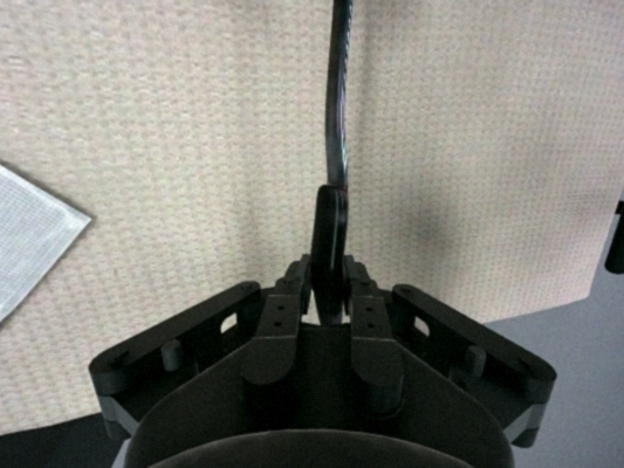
Q1. The spot at pixel (293, 122) — depth (metres)?
A1. 0.203 m

Q2. Work out which of the spot at pixel (379, 459) and the spot at pixel (412, 100) is closer to the camera.
A2. the spot at pixel (379, 459)

Q3. the camera and the spot at pixel (410, 6) less than 0.092 m apart? Reply YES or NO.
A3. NO

Q4. 0.6 m — is the spot at pixel (365, 241) closer than that to the camera? Reply YES or NO.
A4. YES

Q5. i need the depth for the spot at pixel (580, 167)
In metres, please.
A5. 0.272 m

